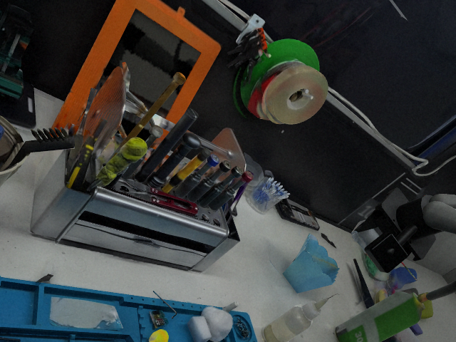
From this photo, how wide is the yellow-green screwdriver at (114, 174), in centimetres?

1.8 cm.

